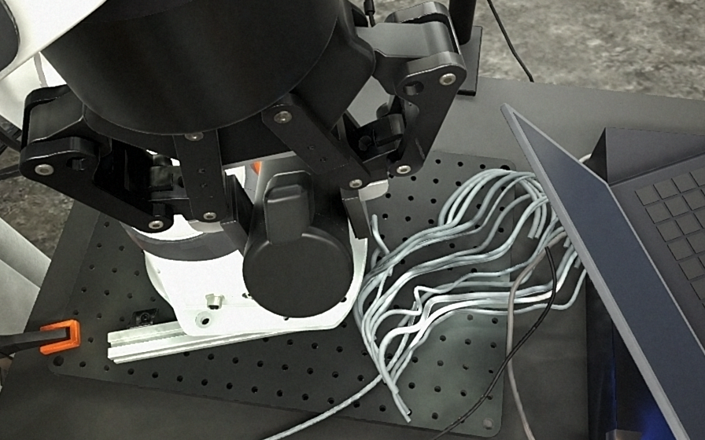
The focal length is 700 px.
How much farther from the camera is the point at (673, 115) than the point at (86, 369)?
Roughly 11.3 cm farther from the camera.
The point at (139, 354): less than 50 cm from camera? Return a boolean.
false
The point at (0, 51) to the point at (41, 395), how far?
approx 69.5 cm
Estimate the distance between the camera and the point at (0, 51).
The camera is 10.3 cm from the point at (0, 51).
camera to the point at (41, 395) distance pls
Its depth is about 71.5 cm.
